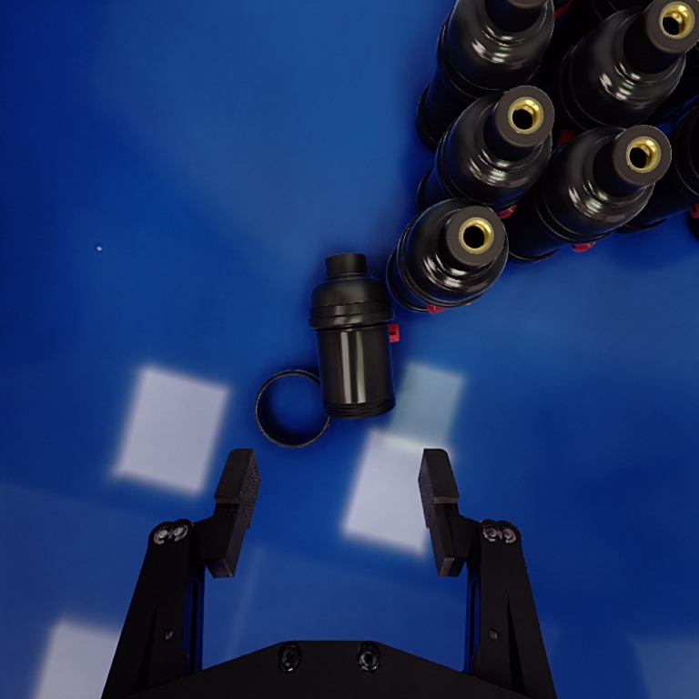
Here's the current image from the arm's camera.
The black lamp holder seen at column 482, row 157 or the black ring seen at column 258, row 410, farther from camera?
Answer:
black ring
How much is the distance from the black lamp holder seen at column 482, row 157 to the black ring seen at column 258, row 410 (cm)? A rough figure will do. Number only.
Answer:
15
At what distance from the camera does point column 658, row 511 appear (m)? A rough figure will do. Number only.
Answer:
0.19
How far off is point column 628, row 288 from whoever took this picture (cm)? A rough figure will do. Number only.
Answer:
18
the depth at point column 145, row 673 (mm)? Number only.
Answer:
81
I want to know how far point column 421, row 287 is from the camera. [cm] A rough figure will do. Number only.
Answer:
13
